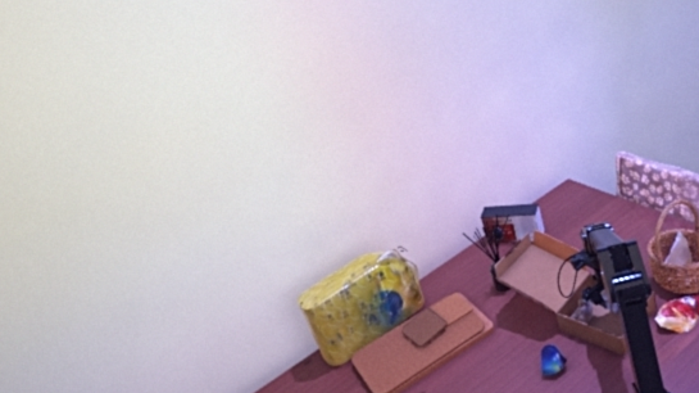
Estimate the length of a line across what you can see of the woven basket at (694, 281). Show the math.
Physical size ≈ 26.7 cm
Edges: (678, 200), (684, 293)
Size in the image = √((684 - 678)² + (293 - 200)²) = 93 px
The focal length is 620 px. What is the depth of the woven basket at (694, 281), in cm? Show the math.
Distance = focal length × physical size / size in the image = 620 × 26.7 / 93 = 178.0 cm
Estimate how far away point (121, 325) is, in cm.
165.7
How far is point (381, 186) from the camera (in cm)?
203.6
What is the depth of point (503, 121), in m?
2.279
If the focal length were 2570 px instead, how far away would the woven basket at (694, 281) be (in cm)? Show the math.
Distance = focal length × physical size / size in the image = 2570 × 26.7 / 93 = 737.8 cm
